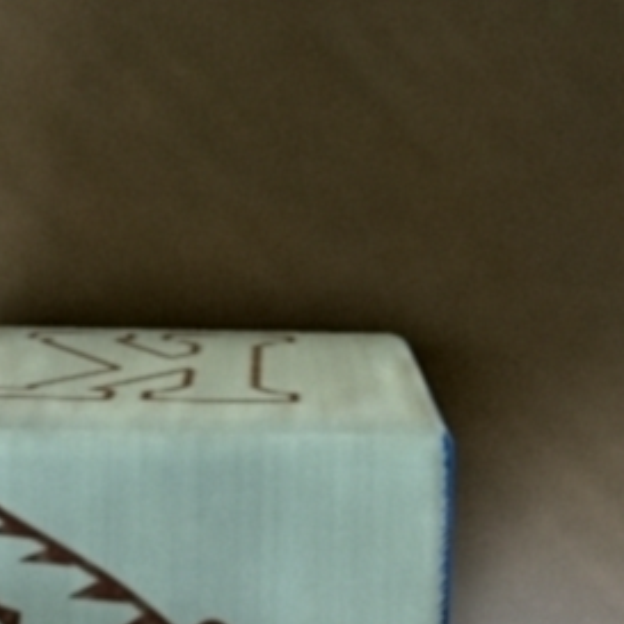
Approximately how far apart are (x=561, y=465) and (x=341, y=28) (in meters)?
0.03

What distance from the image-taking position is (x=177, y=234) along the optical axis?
0.12 meters

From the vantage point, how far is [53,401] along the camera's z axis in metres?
0.09

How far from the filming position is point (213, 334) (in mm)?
116

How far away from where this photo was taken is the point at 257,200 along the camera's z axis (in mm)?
118

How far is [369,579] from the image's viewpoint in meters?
0.09

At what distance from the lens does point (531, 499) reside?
12.2cm

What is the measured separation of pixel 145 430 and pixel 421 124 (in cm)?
3.7

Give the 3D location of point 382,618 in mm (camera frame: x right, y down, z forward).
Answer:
(4, 16, 91)

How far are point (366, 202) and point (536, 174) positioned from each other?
1.2 cm

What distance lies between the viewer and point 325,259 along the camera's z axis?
0.12 metres

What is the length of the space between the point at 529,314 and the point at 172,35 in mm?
32

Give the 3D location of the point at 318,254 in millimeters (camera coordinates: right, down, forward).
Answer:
(0, -4, 119)

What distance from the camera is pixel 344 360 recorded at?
10.8 centimetres

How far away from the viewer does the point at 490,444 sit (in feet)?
0.40

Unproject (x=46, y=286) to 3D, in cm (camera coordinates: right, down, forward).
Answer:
(-1.9, -0.2, 11.9)

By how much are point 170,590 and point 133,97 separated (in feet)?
0.13
